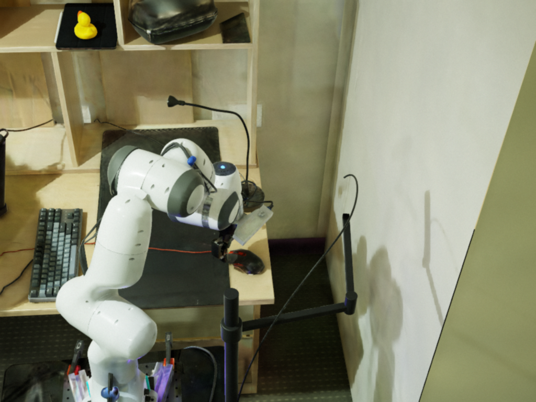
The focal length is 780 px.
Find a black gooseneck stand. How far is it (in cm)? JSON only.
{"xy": [171, 103], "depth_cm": 216.2}
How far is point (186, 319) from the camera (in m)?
2.57
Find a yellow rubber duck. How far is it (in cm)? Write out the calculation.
Pixel: (86, 33)
Edge pixels: (83, 39), (88, 16)
Apparent span = √((88 - 83)² + (39 - 16)²) = 24 px
Real span ≈ 6.6 cm
Depth = focal length × real span / apparent span = 780 × 6.6 / 24 = 214.5 cm
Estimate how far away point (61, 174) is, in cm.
262.0
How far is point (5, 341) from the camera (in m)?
3.05
